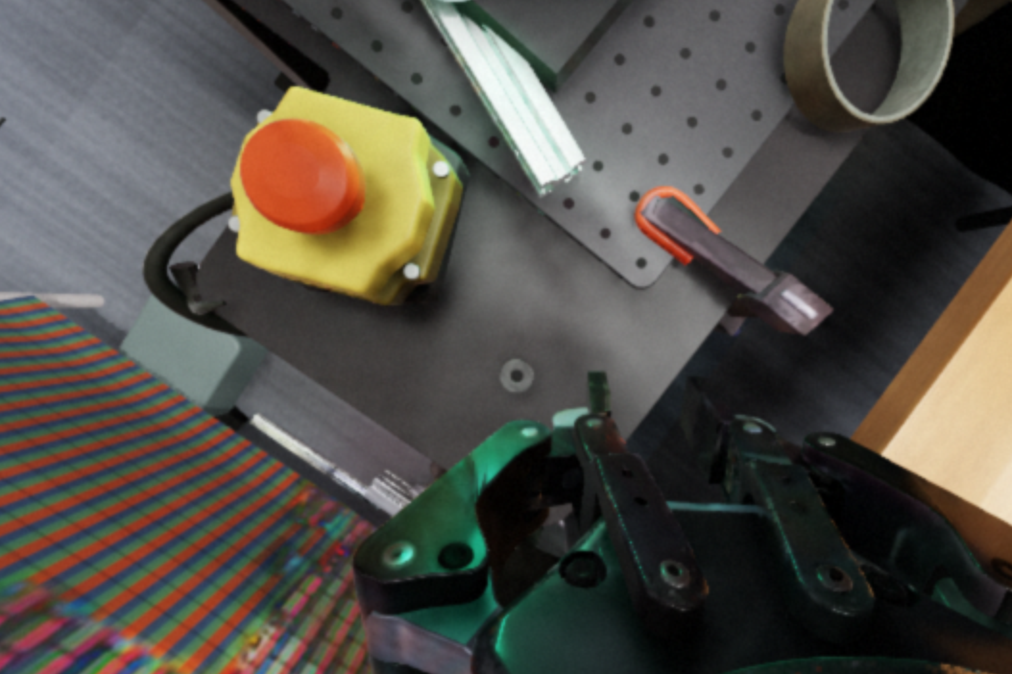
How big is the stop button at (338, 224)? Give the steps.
Actual size: about 8.1 cm
Endpoints: (321, 291), (370, 107)
Apparent size = sqrt((370 - 321)^2 + (291 - 107)^2) = 190 px
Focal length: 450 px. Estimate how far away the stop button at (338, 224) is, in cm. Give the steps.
Distance = focal length * actual size / apparent size = 450 * 8.1 / 190 = 19.2 cm
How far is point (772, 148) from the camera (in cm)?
25.8
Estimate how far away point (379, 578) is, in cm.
7.3
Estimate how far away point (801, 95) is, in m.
0.24
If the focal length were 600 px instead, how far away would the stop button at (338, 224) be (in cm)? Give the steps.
Distance = focal length * actual size / apparent size = 600 * 8.1 / 190 = 25.6 cm
